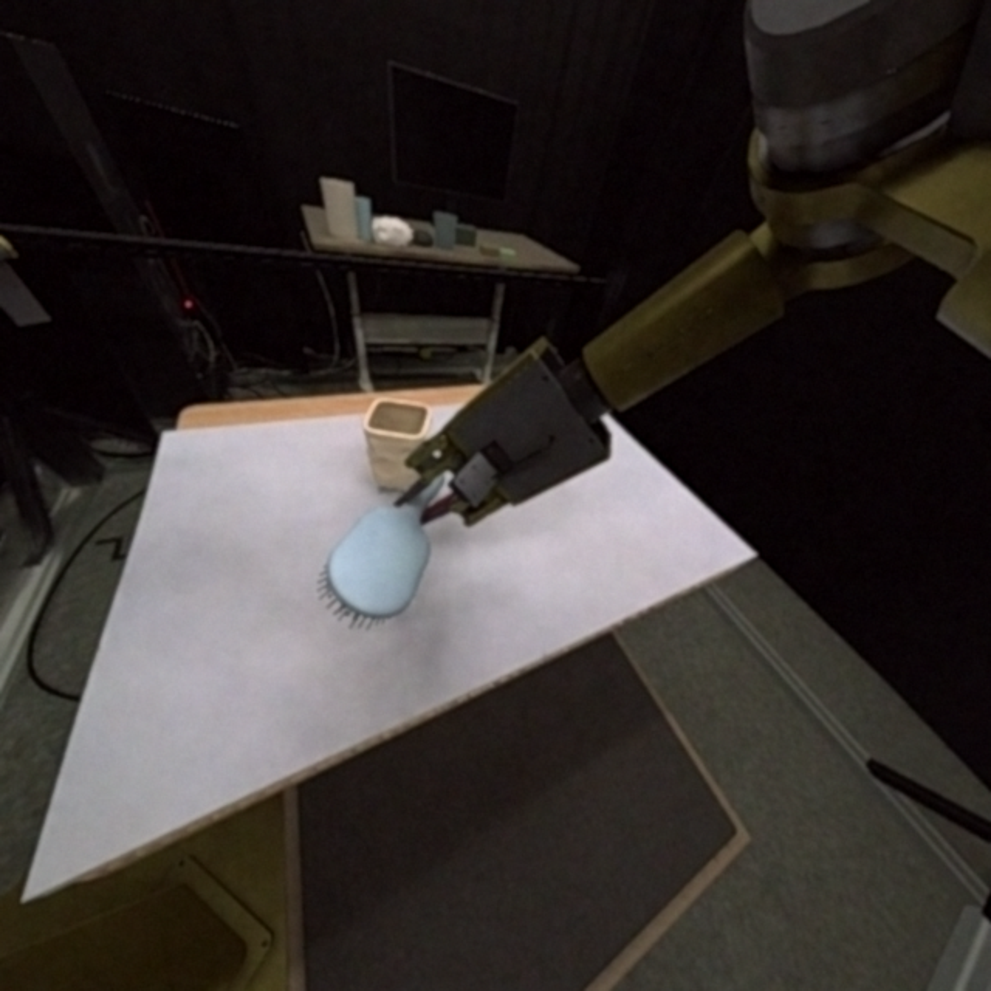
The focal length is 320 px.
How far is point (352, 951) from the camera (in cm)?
33.6
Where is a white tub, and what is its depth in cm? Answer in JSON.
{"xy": [346, 212], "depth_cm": 107.8}
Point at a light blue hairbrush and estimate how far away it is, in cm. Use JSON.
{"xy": [370, 584], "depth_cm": 22.6}
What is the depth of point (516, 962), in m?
0.349
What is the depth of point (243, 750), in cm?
26.3
